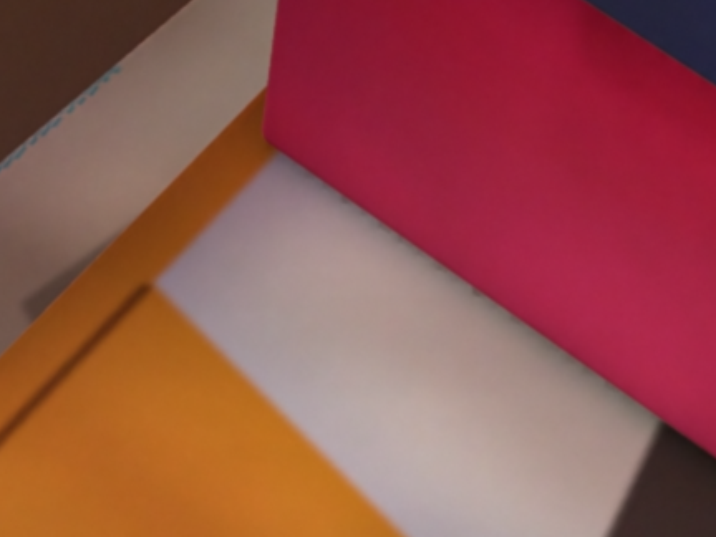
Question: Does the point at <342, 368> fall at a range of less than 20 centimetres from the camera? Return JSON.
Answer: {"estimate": false}

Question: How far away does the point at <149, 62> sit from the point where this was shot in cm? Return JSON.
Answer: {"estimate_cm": 39.0}

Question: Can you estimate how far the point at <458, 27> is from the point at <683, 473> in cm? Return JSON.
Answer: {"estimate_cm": 4.2}

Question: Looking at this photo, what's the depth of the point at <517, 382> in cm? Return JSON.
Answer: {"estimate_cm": 31.4}

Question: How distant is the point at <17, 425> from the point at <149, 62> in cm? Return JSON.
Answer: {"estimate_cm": 8.7}

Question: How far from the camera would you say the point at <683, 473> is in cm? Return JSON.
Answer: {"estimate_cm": 30.9}

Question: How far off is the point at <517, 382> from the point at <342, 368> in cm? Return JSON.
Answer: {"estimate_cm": 1.5}

